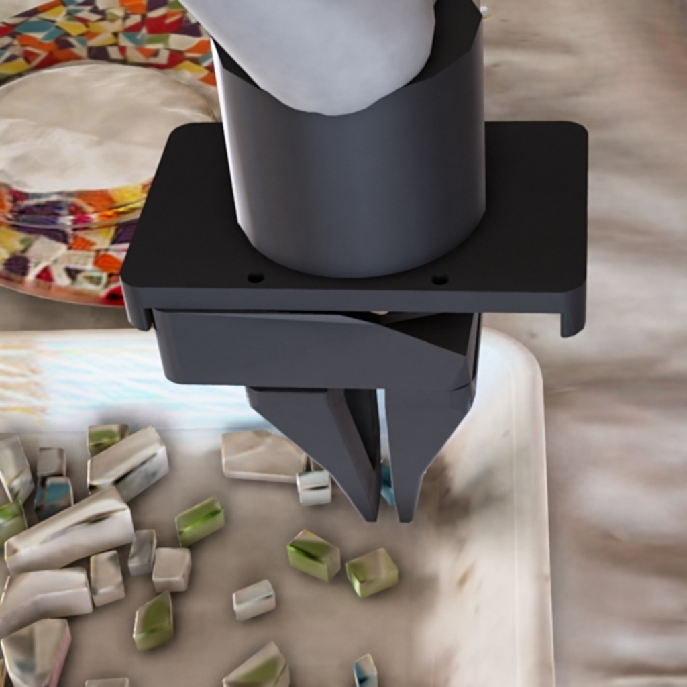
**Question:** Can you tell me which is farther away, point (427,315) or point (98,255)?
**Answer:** Point (98,255).

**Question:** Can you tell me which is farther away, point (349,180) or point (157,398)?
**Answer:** Point (157,398).

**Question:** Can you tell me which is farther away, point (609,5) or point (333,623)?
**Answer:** Point (609,5).

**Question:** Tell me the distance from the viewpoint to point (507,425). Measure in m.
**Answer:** Roughly 0.426 m.

